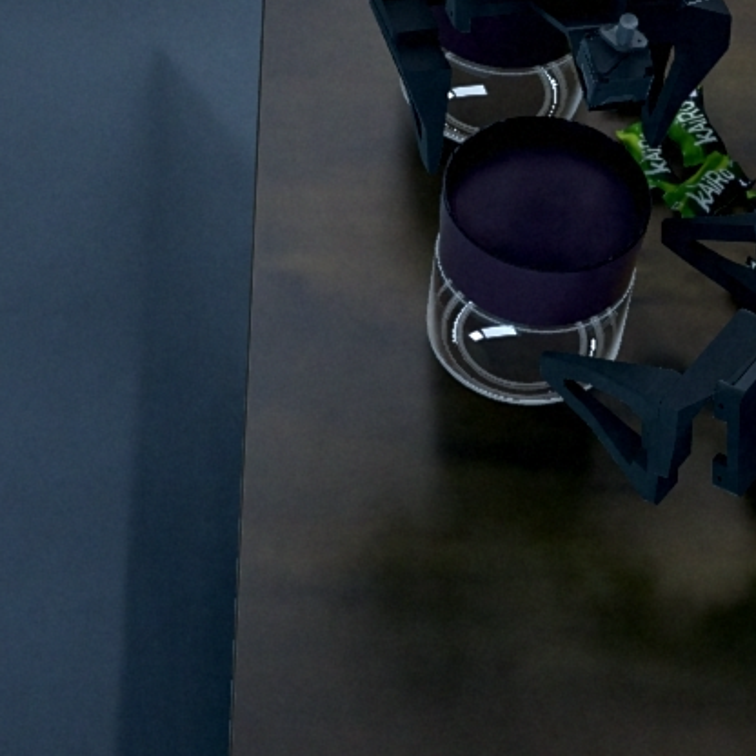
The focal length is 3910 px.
| grip width for the purple lid located at (546,233) | 0.1 m |
| the green candy located at (716,189) depth value | 1.9 m |
| camera depth of the purple lid located at (546,233) | 1.7 m |
